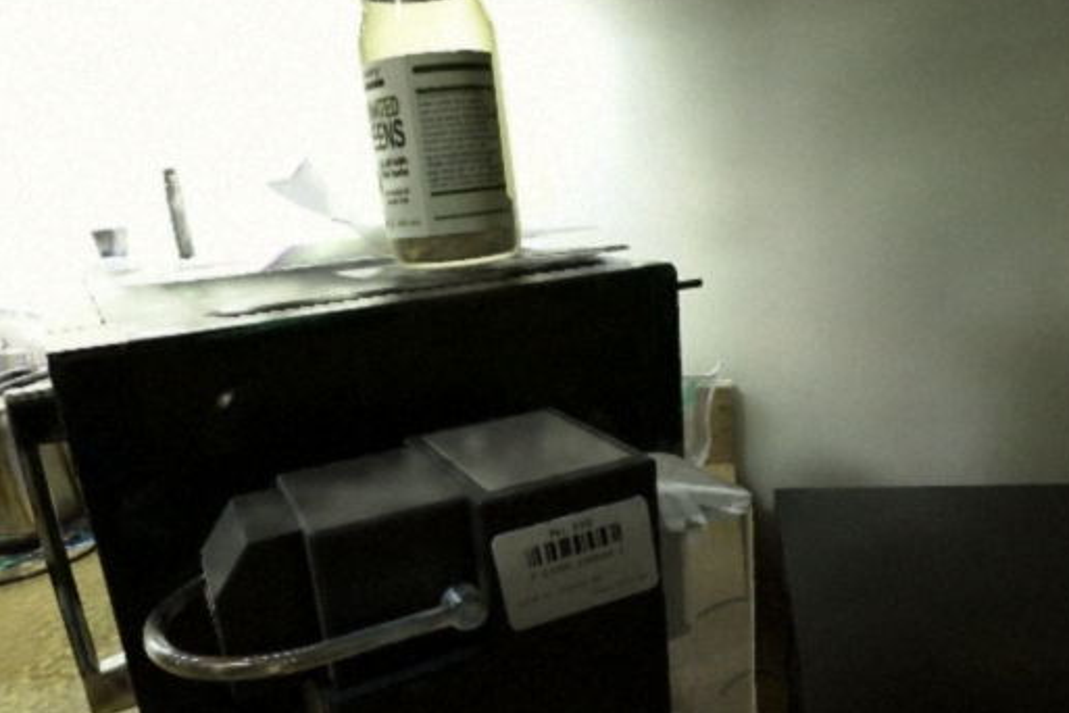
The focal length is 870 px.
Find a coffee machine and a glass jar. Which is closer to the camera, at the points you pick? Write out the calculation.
Coffee machine: at (509, 599), depth ≈ 37.6 cm
Glass jar: at (455, 84), depth ≈ 53.5 cm
Compare the depths: 37.6 < 53.5
Answer: coffee machine
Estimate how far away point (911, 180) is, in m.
0.949
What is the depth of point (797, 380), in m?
1.033
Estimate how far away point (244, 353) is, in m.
0.437
